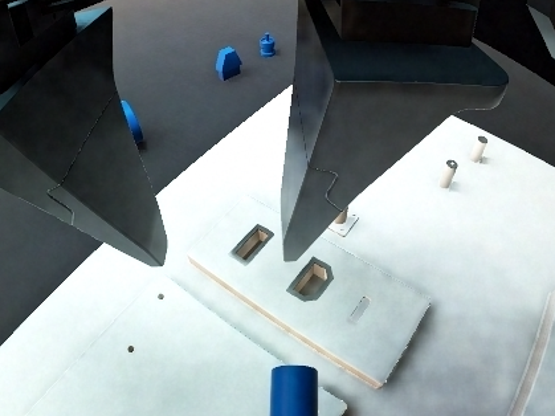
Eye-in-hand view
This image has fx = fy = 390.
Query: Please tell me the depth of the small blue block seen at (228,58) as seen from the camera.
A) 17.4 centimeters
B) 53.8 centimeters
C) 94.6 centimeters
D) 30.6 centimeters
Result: D
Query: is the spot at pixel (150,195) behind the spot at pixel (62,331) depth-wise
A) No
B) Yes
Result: A
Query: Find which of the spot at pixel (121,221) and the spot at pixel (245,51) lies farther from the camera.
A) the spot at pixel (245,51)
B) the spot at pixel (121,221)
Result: A
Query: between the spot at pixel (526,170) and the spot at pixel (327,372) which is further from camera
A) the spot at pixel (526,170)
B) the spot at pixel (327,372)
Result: A
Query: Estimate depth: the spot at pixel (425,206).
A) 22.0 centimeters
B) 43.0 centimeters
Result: A
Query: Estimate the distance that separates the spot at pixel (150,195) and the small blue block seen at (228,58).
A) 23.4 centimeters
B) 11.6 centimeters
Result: A
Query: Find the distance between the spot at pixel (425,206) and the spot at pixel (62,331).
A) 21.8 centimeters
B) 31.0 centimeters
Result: A
